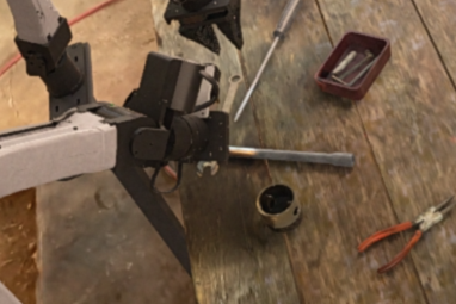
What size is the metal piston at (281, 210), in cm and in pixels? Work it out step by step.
Real size ~ 7.1 cm
Edge pixels: (268, 184), (291, 231)
Size in the image = sqrt((291 - 268)**2 + (231 - 184)**2) = 52 px
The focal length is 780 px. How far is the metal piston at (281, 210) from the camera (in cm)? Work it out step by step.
Depth = focal length * real size / size in the image = 780 * 7.1 / 52 = 106.5 cm
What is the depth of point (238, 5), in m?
1.09
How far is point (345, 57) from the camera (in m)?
1.23
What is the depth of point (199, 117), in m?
1.01
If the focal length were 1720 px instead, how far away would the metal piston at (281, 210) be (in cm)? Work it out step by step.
Depth = focal length * real size / size in the image = 1720 * 7.1 / 52 = 234.8 cm
